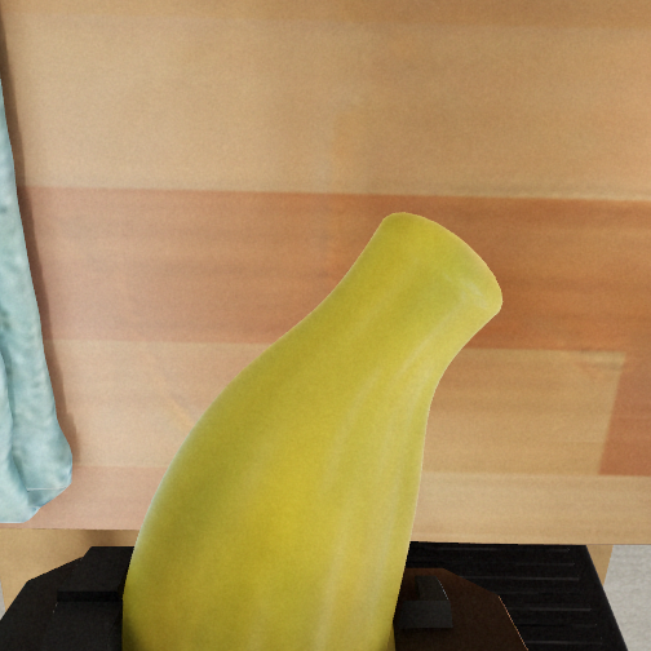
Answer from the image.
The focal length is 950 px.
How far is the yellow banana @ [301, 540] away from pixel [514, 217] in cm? 9.8 centimeters
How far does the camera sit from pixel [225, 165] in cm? 16.3 centimeters
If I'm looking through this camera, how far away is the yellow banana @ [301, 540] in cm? 8.7 centimeters
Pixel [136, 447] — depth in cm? 19.1 centimeters
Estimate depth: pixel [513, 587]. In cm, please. 53.8 centimeters
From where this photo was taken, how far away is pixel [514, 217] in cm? 16.9 centimeters
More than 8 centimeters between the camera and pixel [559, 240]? yes
